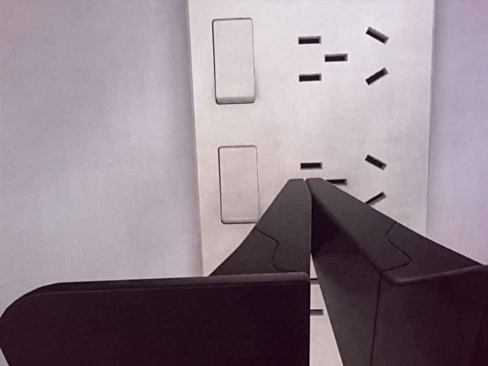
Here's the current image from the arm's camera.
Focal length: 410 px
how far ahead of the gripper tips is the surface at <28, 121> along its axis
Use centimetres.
7.2
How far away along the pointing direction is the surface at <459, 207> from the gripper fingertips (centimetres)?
5.9
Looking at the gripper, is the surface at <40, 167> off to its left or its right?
left
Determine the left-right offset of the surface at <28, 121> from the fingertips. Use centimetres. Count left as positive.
11.0
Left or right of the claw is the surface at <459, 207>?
right
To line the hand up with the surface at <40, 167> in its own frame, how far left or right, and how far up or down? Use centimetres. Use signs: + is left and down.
(10.6, 2.3)
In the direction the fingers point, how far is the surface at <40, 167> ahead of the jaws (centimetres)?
6.6
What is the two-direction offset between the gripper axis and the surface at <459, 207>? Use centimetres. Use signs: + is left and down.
(-7.7, 3.7)
